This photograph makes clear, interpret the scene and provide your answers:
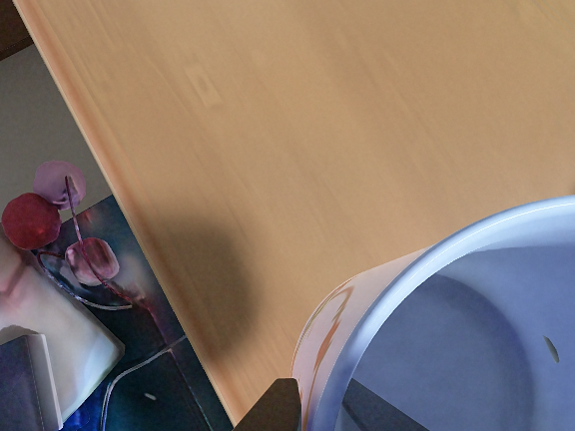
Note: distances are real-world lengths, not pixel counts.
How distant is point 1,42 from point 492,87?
39.63 inches

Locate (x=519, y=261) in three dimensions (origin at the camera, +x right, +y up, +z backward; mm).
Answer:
(56, -11, -130)

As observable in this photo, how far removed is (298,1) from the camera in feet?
1.210

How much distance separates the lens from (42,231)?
593 millimetres

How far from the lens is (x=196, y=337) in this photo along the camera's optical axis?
324 millimetres

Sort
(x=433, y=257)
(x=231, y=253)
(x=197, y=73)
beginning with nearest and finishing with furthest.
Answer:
(x=433, y=257)
(x=231, y=253)
(x=197, y=73)

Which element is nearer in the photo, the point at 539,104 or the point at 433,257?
the point at 433,257

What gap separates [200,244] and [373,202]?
0.380 feet

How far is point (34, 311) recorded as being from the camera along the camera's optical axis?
1.952ft

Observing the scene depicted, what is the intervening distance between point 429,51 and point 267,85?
0.114 m

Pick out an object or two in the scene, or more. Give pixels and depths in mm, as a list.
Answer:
- dark box (18, 385): 527 mm

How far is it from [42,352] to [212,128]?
0.375 meters

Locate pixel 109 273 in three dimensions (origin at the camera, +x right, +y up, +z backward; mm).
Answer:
(-205, -67, -599)

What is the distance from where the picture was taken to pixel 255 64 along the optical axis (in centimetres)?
35.9

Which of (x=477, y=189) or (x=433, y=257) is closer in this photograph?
(x=433, y=257)

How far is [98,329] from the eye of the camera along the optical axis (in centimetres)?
59.5

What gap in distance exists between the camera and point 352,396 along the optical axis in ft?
0.298

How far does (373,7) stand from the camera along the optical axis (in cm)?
36.9
